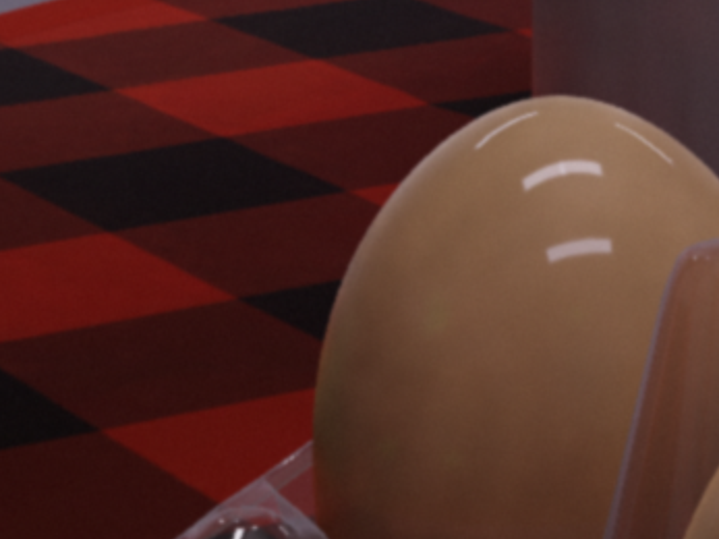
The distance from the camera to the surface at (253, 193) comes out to 552 millimeters.
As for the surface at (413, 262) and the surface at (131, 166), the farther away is the surface at (131, 166).
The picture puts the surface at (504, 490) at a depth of 304 millimeters.
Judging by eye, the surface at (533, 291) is 303 millimeters from the camera.
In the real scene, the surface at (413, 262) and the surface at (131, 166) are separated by 263 millimeters, point to point.
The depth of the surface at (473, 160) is 312 millimeters.
